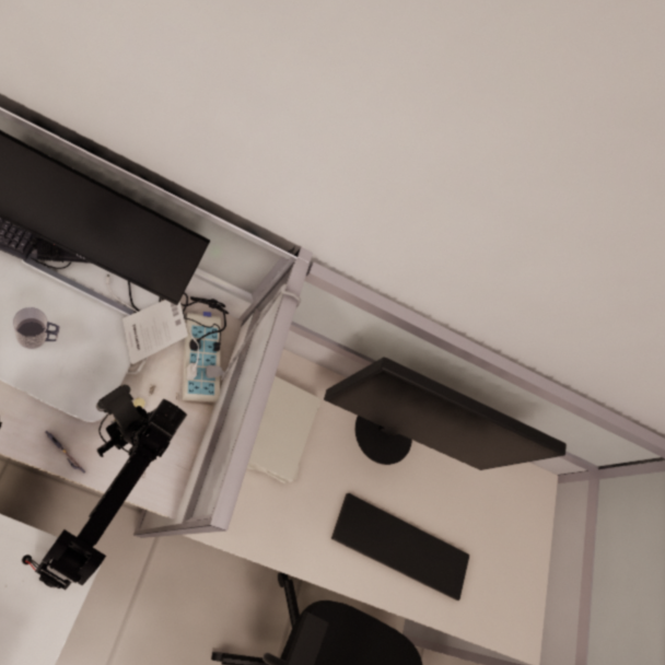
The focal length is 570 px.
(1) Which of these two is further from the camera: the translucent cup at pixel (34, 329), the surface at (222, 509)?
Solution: The translucent cup at pixel (34, 329).
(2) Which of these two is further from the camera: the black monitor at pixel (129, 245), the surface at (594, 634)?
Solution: The surface at (594, 634).
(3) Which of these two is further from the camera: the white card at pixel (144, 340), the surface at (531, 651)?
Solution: The surface at (531, 651).
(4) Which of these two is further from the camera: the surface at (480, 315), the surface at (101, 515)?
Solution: The surface at (480, 315).
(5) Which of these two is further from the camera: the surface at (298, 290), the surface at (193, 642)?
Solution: The surface at (193, 642).
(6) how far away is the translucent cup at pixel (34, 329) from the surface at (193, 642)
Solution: Approximately 135 cm.
